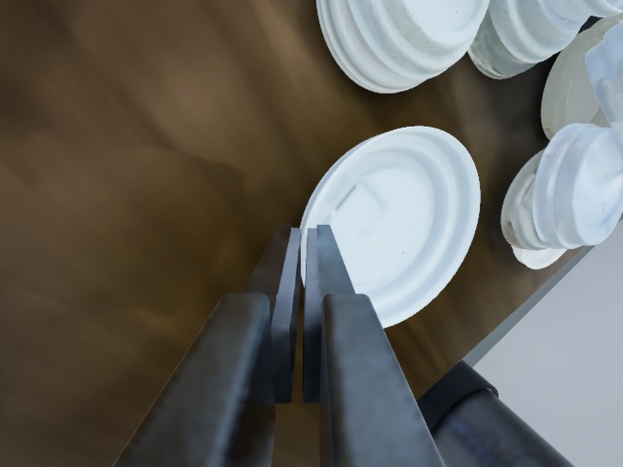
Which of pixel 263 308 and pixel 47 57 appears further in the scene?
pixel 47 57

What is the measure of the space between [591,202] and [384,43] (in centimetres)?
17.9

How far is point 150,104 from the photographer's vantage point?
112 millimetres

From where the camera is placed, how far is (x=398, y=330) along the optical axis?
0.719 feet

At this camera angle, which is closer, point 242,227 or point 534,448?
point 242,227

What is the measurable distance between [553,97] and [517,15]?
82 millimetres

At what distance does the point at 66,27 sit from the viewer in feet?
0.315

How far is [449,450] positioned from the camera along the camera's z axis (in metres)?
0.398

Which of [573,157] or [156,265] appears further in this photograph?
[573,157]

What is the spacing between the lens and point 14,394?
0.129m

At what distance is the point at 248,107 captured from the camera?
0.413 feet

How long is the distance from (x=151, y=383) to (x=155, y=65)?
16.3cm

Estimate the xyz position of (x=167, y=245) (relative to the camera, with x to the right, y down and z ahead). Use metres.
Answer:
(-0.071, 0.006, 0.133)

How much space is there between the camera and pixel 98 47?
10.1 centimetres

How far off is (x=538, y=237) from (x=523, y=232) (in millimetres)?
11

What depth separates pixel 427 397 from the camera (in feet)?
1.440

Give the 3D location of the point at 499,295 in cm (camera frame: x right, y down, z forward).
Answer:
(18.1, 5.9, 25.8)
